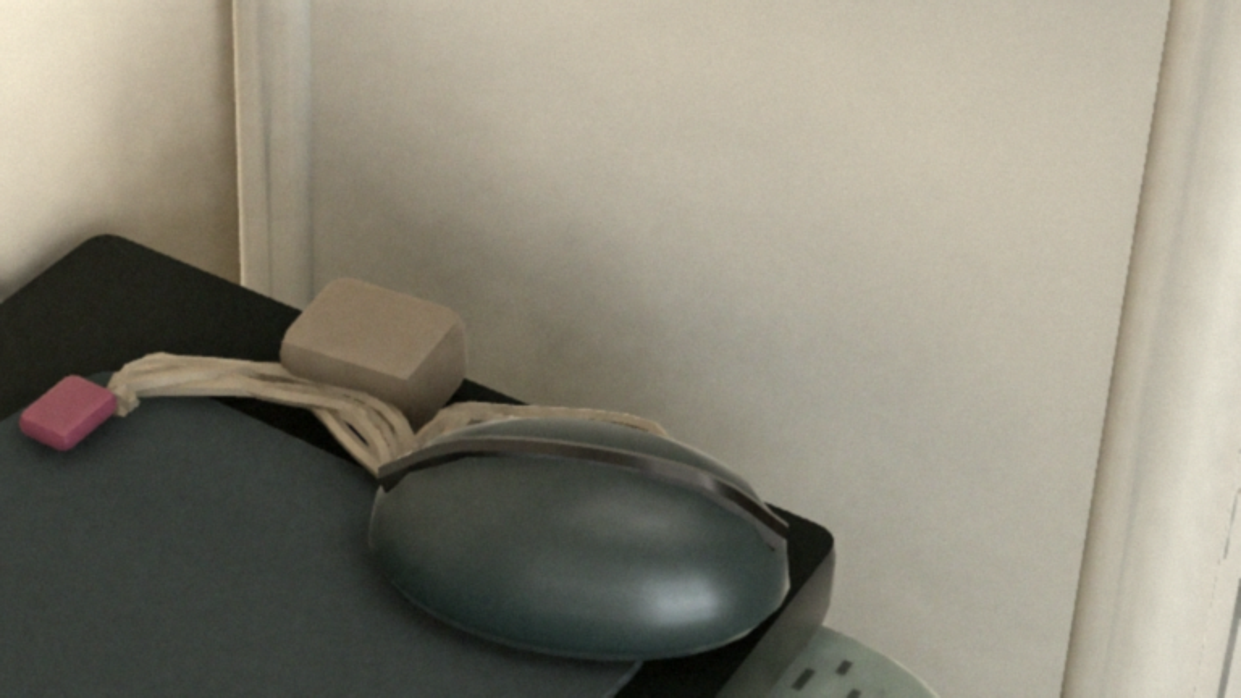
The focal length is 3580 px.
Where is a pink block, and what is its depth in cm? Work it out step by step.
Location: (63, 420)
Edges: (36, 439), (99, 386)
Size in pixels = √((99 - 36)² + (439 - 386)²) = 82 px
Real size ≈ 2.1 cm
Distance = focal length · real size / size in pixels = 3580 · 2.1 / 82 = 91.7 cm
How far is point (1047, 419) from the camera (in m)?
0.88
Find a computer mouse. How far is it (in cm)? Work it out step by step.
Location: (496, 493)
Edges: (371, 512), (788, 564)
Size in pixels = √((788 - 371)² + (564 - 512)²) = 420 px
Real size ≈ 9.7 cm
Distance = focal length · real size / size in pixels = 3580 · 9.7 / 420 = 82.7 cm
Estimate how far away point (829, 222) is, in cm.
88.8
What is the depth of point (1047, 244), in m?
0.85
